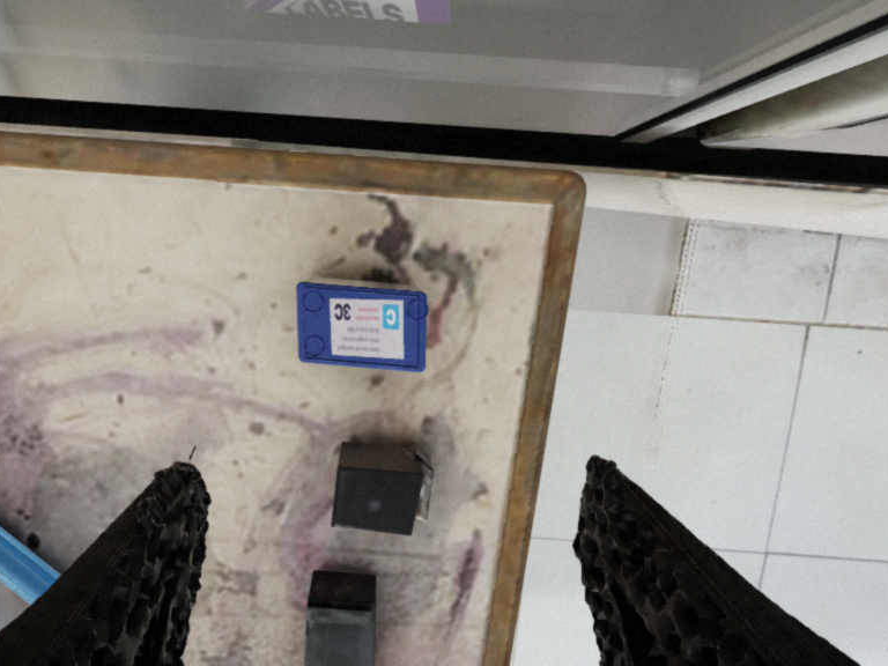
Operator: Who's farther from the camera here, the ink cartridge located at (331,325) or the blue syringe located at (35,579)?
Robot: The blue syringe.
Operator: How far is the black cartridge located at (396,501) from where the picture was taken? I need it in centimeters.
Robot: 21.7 centimeters.
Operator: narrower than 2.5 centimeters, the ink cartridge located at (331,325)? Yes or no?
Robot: No.
